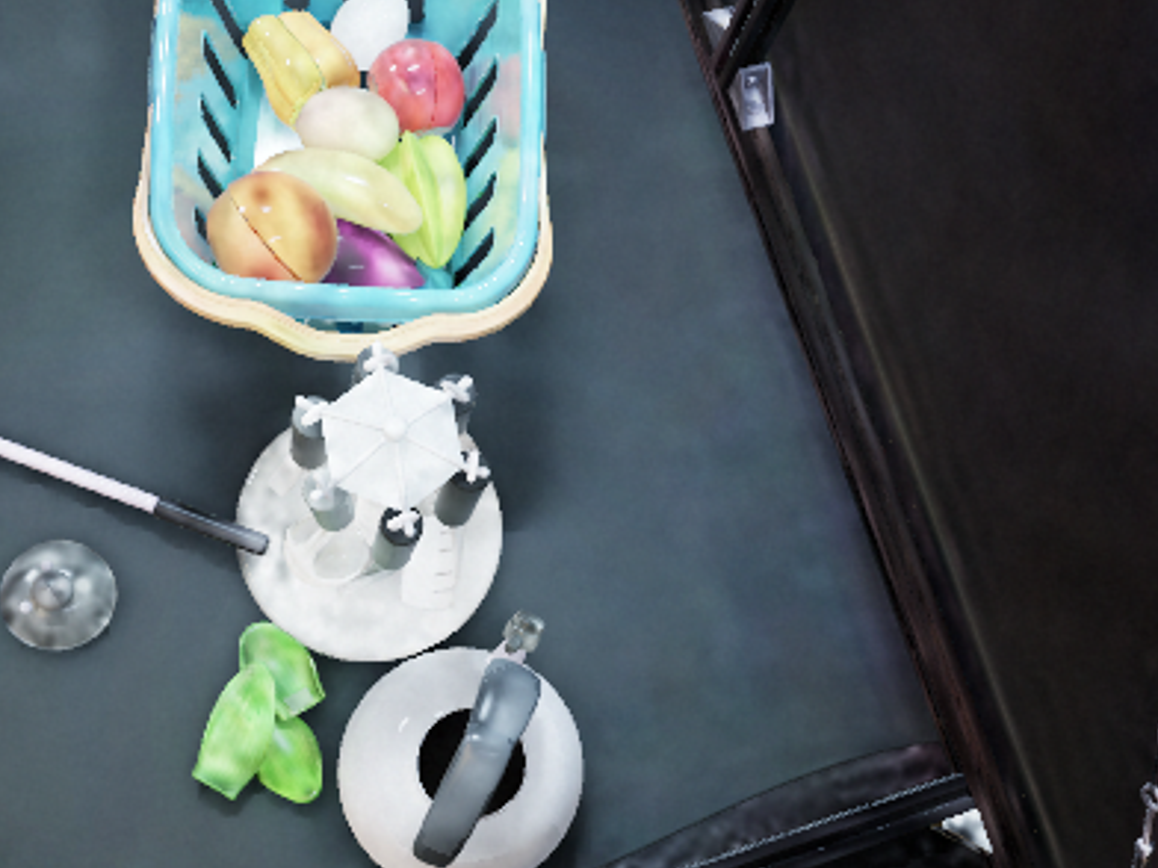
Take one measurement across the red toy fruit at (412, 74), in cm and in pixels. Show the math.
Physical span ≈ 5.5 cm
Edges: (393, 43), (448, 132)
Span in the image = √((448 - 393)² + (132 - 43)²) = 105 px
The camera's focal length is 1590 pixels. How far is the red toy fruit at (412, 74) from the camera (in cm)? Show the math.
Depth = focal length × physical span / span in the image = 1590 × 5.5 / 105 = 83.3 cm
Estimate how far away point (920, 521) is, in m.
0.905
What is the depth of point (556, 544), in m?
0.867
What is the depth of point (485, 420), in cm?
87.4
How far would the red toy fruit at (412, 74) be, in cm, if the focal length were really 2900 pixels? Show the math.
Depth = focal length × physical span / span in the image = 2900 × 5.5 / 105 = 151.9 cm
